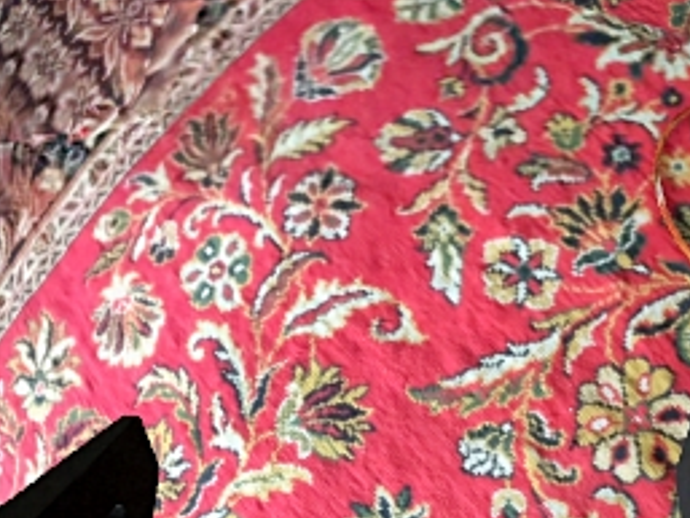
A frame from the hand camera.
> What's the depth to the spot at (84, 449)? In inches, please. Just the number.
3.8
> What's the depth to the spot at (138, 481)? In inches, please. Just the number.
4.3
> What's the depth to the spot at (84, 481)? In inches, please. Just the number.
3.6
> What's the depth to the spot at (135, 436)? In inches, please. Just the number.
4.3
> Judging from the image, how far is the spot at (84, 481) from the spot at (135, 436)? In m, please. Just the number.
0.018
